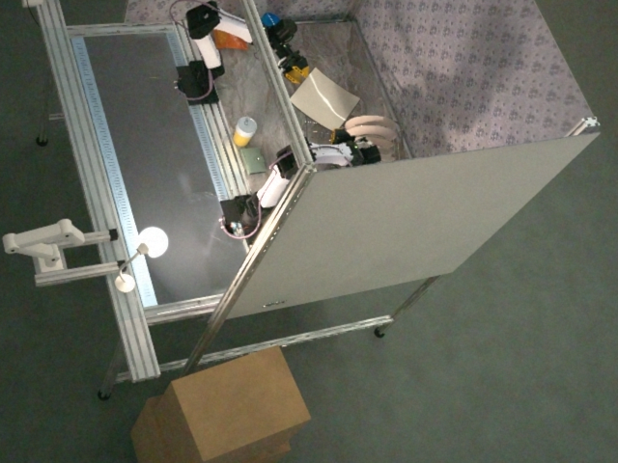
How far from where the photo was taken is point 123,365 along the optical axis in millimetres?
3704

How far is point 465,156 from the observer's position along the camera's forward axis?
100.34 inches

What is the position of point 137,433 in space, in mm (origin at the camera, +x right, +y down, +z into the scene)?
(-655, 773, 3461)

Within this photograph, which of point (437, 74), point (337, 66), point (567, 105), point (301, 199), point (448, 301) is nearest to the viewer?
point (301, 199)

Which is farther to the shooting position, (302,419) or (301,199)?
(302,419)

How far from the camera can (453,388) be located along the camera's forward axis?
13.577 feet

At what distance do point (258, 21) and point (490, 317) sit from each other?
7.953ft

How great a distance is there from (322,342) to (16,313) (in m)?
1.306

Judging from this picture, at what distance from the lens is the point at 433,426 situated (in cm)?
401.5

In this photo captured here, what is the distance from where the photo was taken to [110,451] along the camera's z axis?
138.90 inches

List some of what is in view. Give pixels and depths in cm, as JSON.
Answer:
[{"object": "green rectangular case", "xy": [253, 165], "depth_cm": 338.8}]

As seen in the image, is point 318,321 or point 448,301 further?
point 448,301

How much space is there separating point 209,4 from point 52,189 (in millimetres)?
1307

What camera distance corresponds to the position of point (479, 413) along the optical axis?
4120mm

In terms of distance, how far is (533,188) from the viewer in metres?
2.980

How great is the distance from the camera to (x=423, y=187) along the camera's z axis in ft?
8.704

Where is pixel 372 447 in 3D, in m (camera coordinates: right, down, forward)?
(0.271, 0.925, 3.880)

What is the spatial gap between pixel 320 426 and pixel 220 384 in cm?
98.9
